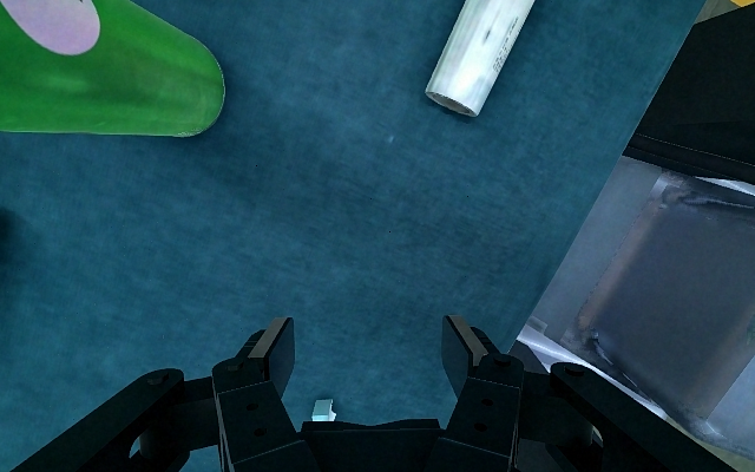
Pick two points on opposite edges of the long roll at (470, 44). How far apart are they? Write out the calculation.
Physical size ≈ 3.6 cm
Edge pixels: (450, 35), (504, 60)
Size in pixels = √((504 - 450)² + (60 - 35)²) = 60 px
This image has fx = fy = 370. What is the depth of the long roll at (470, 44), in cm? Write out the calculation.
Depth = focal length × physical size / size in pixels = 370 × 3.6 / 60 = 22.2 cm
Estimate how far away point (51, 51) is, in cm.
11.5
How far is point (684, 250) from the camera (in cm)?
37.5
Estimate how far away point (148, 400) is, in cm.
8.9
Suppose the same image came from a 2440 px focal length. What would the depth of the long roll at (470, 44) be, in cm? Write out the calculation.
Depth = focal length × physical size / size in pixels = 2440 × 3.6 / 60 = 146.4 cm
